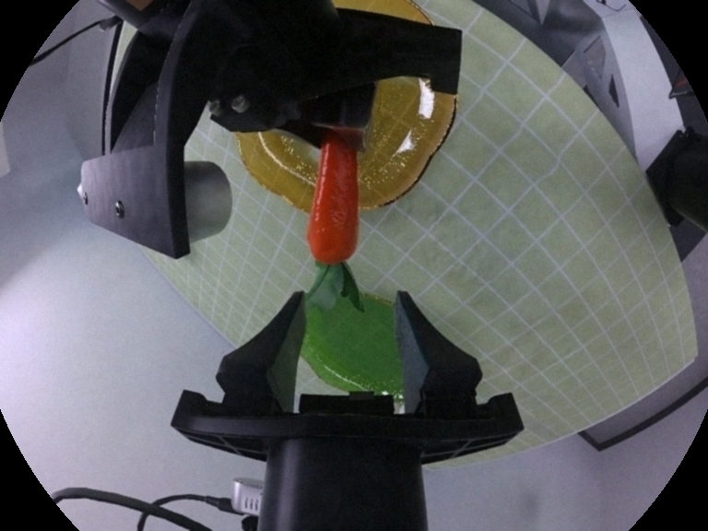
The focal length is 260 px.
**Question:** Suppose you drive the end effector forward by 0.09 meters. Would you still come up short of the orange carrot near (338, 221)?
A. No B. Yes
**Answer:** A. No

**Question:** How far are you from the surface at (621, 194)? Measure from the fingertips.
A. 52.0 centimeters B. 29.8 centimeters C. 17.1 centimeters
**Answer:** B. 29.8 centimeters

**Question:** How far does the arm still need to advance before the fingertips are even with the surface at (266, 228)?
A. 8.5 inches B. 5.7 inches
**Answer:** A. 8.5 inches

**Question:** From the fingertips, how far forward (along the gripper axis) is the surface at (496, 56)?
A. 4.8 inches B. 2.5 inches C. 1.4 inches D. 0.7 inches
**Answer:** A. 4.8 inches

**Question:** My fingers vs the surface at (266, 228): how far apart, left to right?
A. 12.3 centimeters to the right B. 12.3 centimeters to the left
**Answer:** B. 12.3 centimeters to the left

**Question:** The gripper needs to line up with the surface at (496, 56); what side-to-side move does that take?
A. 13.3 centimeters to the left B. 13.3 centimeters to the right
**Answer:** B. 13.3 centimeters to the right

